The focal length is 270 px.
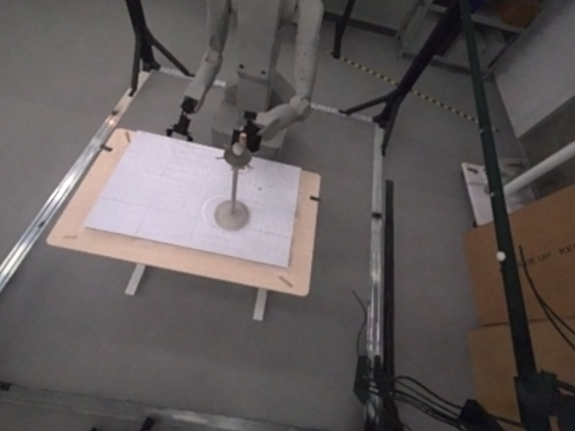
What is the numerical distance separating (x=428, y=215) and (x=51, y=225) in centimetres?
253.4

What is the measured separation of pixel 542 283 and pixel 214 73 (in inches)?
82.33

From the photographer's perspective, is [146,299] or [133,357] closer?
[133,357]

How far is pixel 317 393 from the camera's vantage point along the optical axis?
1.455m

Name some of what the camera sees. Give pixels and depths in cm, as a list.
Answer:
- utensil stand (229, 219): 109.9 cm

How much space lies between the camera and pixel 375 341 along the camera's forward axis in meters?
1.612

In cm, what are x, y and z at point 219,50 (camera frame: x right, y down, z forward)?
(-40.1, -96.4, 156.1)

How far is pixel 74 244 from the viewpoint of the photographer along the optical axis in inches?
38.13

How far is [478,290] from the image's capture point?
1.873 m

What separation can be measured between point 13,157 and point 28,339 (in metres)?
1.187

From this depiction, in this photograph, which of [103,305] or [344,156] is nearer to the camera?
[103,305]

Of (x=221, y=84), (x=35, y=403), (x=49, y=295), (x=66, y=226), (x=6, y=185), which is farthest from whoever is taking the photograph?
(x=221, y=84)

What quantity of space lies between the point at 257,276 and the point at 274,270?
7.2cm

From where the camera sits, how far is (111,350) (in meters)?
1.344

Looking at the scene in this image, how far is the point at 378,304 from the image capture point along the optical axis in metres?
1.719

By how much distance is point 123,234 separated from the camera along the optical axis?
1.016 metres

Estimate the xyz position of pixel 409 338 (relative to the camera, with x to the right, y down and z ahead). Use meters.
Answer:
(0.714, 0.726, 1.689)

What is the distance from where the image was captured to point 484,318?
1787 mm
